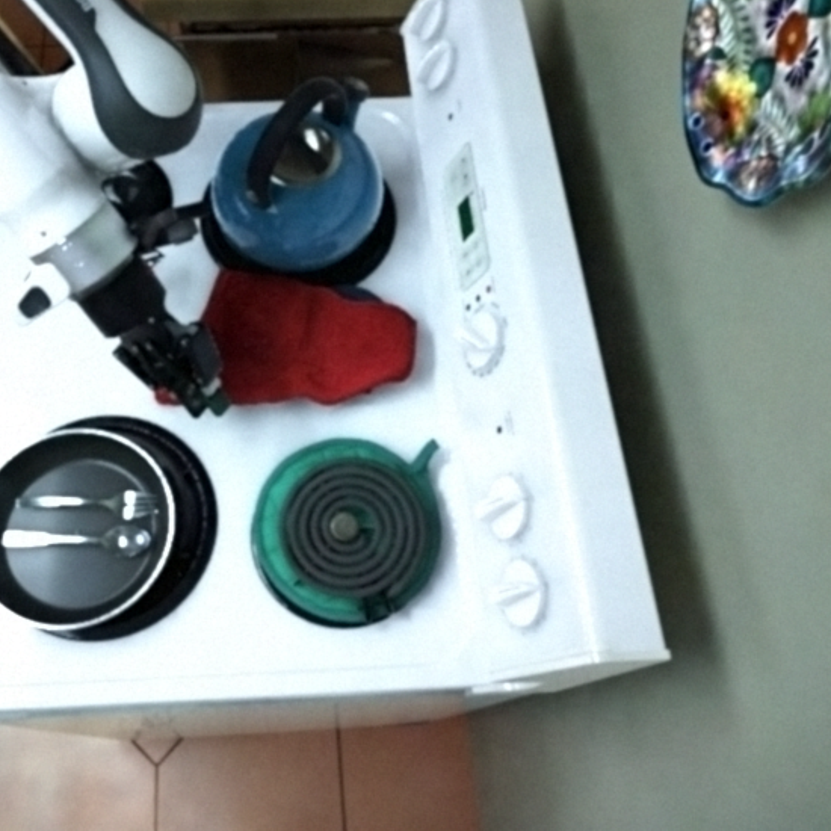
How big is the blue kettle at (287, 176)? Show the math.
Actual size ≈ 19.4 cm
Opposite edges: (211, 189), (377, 163)
Size in the image = √((377 - 211)² + (189 - 163)²) = 168 px
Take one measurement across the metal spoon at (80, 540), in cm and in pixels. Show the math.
Actual size ≈ 15.3 cm
Opposite edges: (3, 540), (149, 540)
Size in the image = 149 - 3 = 146 px
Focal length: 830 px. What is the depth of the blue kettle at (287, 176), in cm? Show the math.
Depth = focal length · actual size / size in the image = 830 · 19.4 / 168 = 95.8 cm
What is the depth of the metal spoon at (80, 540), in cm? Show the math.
Depth = focal length · actual size / size in the image = 830 · 15.3 / 146 = 87.0 cm
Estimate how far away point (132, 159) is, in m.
0.71
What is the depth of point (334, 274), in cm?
102.4
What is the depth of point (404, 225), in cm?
104.2
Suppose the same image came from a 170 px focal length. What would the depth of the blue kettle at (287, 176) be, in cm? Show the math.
Depth = focal length · actual size / size in the image = 170 · 19.4 / 168 = 19.6 cm
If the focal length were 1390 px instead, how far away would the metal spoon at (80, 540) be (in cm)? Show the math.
Depth = focal length · actual size / size in the image = 1390 · 15.3 / 146 = 145.7 cm
